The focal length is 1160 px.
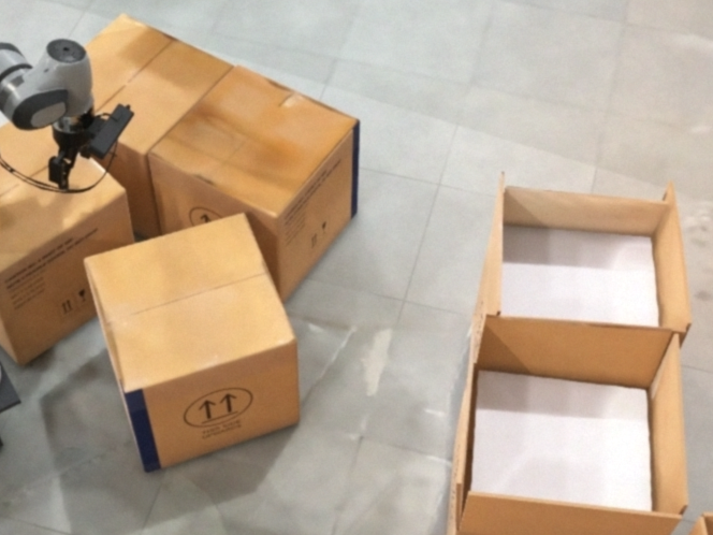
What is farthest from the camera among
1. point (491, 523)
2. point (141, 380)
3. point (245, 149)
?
point (245, 149)

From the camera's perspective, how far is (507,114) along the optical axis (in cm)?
298.0

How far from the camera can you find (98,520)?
2.284 metres

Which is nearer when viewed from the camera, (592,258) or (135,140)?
(592,258)

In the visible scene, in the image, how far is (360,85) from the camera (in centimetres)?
303.4

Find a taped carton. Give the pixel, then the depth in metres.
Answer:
[166,350], 2.150 metres

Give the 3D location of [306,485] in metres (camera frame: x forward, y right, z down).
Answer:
(2.339, -0.101, 0.437)

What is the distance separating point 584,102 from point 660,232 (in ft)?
2.775

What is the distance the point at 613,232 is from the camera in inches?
90.91

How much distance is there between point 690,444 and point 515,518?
27.65 inches

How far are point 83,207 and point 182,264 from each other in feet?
0.833

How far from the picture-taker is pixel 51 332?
8.155 feet

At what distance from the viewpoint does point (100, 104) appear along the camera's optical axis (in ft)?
8.321

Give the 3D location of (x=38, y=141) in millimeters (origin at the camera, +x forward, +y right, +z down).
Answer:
(2451, -678, -269)

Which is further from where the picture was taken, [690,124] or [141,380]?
[690,124]

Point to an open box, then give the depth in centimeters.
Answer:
[554,217], 226.7 centimeters

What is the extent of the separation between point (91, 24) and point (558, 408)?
5.863 ft

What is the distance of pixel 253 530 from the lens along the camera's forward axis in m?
2.279

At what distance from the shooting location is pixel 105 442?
2388 mm
